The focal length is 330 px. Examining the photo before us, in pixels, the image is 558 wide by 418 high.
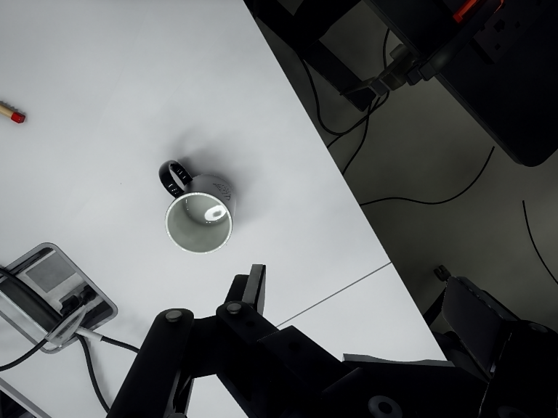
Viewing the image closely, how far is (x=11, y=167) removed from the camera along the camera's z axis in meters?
0.452

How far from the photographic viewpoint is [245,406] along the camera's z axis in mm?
98

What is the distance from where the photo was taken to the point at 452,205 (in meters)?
1.338

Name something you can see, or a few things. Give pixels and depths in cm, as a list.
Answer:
- cup (197, 213): 48.8 cm

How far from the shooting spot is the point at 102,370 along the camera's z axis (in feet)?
1.893

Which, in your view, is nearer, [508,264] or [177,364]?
[177,364]

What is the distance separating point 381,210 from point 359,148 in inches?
10.98

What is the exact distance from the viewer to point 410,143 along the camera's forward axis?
123.9 cm

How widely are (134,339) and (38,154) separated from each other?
0.330 metres

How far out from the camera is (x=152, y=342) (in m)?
0.090

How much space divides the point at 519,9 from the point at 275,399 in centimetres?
40.6

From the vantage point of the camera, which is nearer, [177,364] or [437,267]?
[177,364]

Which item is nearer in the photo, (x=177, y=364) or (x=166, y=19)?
(x=177, y=364)

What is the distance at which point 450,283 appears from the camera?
0.147m

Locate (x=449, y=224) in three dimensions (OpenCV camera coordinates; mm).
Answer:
(713, 65, 1367)

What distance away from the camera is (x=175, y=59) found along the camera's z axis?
42.4 cm

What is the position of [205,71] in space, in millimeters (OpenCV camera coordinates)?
(-98, -182, 432)

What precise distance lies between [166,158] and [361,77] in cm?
90.6
